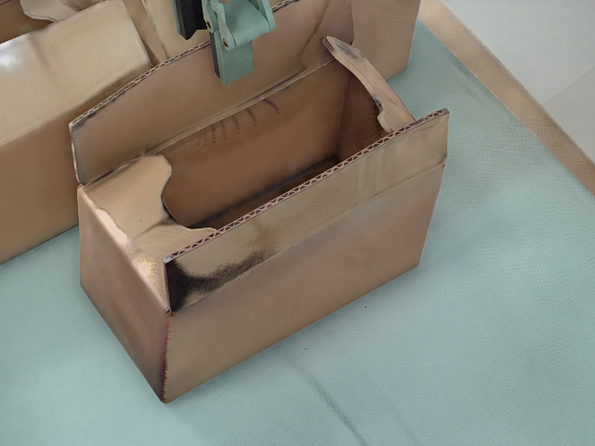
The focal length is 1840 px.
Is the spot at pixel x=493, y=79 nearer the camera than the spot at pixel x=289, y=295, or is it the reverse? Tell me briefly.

Looks like the spot at pixel x=289, y=295.

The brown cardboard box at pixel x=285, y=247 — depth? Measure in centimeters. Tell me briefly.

The camera is 117 cm from the brown cardboard box at pixel x=285, y=247.

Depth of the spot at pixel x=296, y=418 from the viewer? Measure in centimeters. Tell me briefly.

It's about 127 cm away.

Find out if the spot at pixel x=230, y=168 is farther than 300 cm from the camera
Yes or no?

No.

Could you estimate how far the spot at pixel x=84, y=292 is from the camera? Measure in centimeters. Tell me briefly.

It's about 131 cm away.

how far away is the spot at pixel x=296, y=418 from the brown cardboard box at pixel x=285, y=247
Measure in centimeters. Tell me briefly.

approx 15 cm

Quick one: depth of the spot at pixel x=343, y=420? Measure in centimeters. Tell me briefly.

Depth: 127 cm.

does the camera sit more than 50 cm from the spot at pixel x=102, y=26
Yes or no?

Yes.

